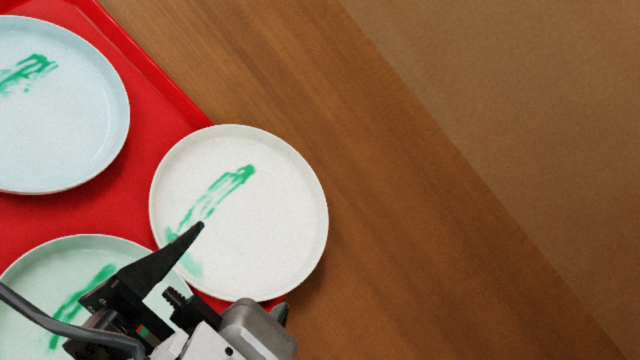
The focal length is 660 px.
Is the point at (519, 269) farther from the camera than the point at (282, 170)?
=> Yes.
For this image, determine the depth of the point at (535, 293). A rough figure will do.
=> 85 centimetres.
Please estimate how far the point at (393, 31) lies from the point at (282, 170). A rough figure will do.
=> 29 centimetres.
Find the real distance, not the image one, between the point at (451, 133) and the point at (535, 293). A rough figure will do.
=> 24 centimetres.
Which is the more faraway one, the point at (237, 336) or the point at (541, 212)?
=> The point at (541, 212).
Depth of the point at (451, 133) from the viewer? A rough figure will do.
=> 89 centimetres.
